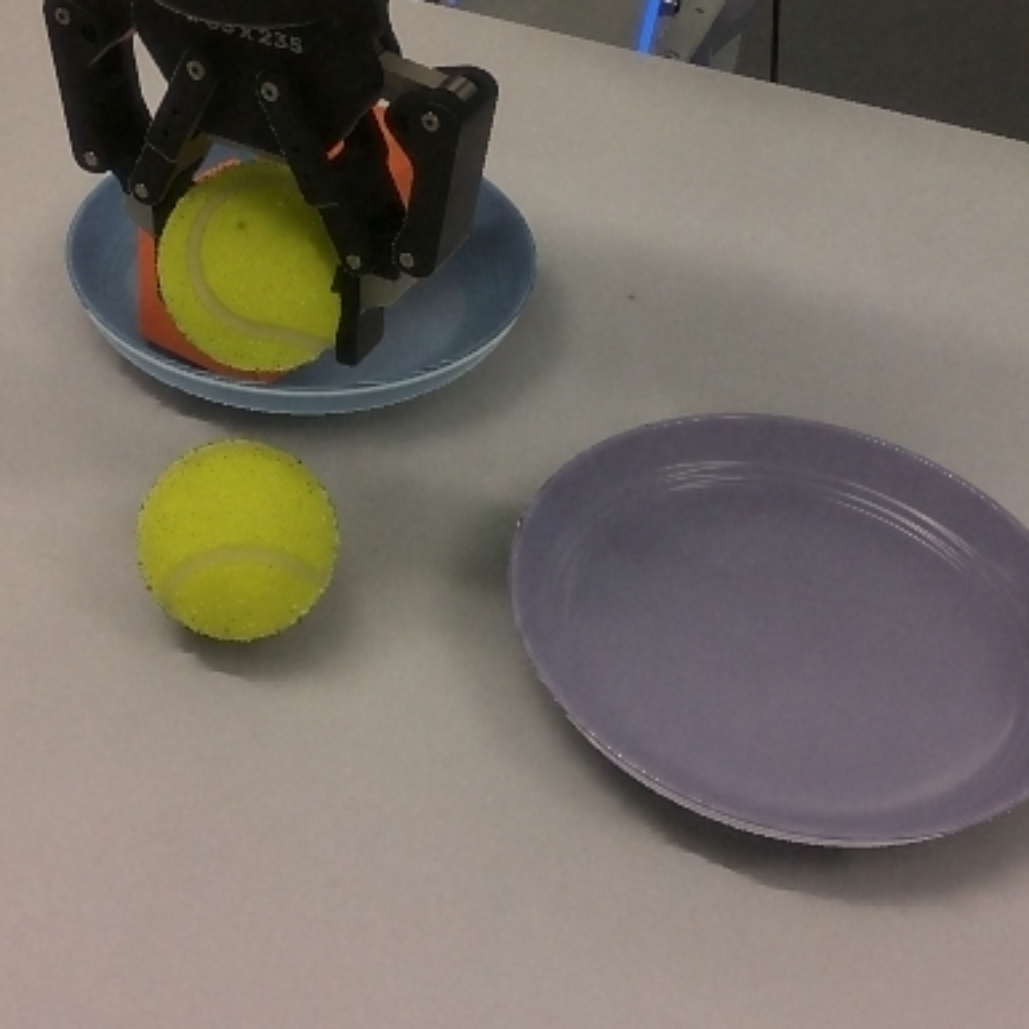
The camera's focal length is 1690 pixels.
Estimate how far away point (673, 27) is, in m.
1.18
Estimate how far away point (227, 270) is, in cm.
50.8
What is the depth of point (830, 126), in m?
0.89
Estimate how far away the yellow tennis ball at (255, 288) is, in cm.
52.0
